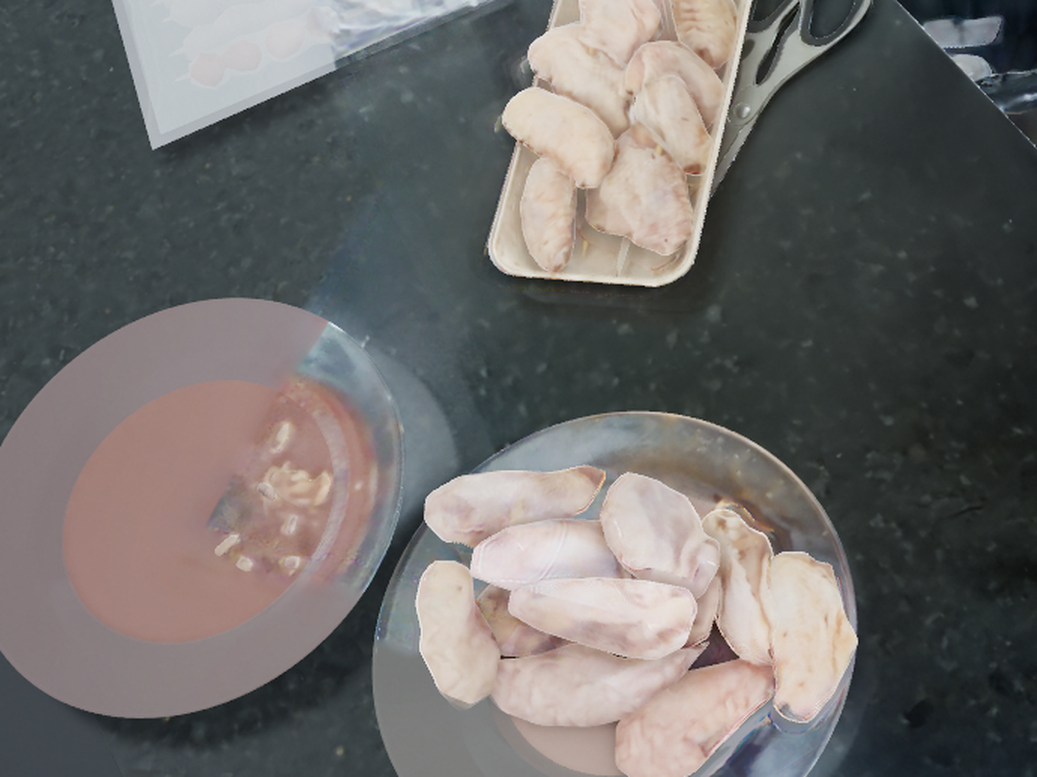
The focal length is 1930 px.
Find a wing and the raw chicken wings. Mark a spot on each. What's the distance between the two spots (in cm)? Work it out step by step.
Wing: at (812, 659), depth ~ 87.2 cm
Raw chicken wings: at (571, 134), depth ~ 104.1 cm
Gap in the image plane ~ 28.0 cm
Depth gap = 104.1 - 87.2 = 16.9 cm
Straight-line distance = sqrt(gap in the image plane**2 + depth gap**2) = sqrt(28.0**2 + 16.9**2) = 32.7 cm
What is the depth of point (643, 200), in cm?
102.8
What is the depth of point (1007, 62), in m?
2.044
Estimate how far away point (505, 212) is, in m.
1.053
